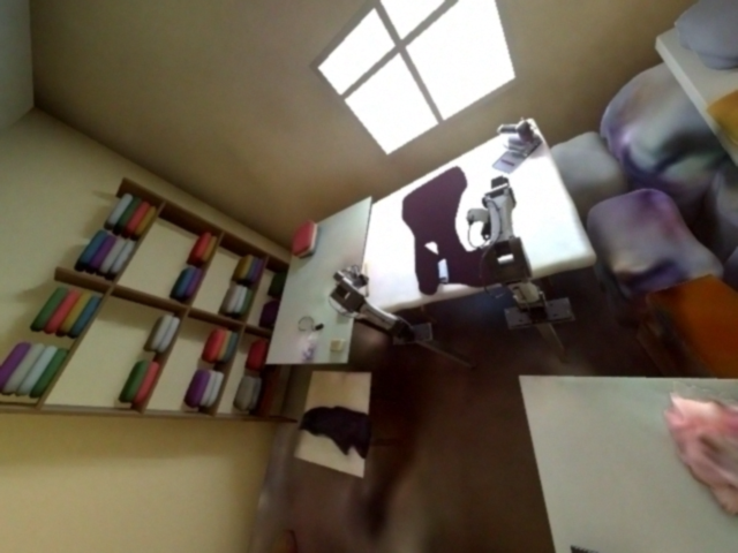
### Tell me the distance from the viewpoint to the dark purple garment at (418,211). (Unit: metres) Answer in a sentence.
Measured from the camera, the dark purple garment at (418,211) is 1.61 metres away.

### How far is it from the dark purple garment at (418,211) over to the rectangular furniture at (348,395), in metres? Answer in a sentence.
The estimated distance from the rectangular furniture at (348,395) to the dark purple garment at (418,211) is 1.25 metres.

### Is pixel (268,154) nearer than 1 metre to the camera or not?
Nope

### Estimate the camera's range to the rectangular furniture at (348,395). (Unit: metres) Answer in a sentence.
In this image, the depth of the rectangular furniture at (348,395) is roughly 1.61 metres.

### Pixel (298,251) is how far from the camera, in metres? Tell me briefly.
The scene depth at pixel (298,251) is 2.19 metres.

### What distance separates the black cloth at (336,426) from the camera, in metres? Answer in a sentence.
As far as I can tell, the black cloth at (336,426) is 1.55 metres from the camera.

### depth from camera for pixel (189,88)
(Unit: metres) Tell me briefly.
The photo places pixel (189,88) at a depth of 1.70 metres.

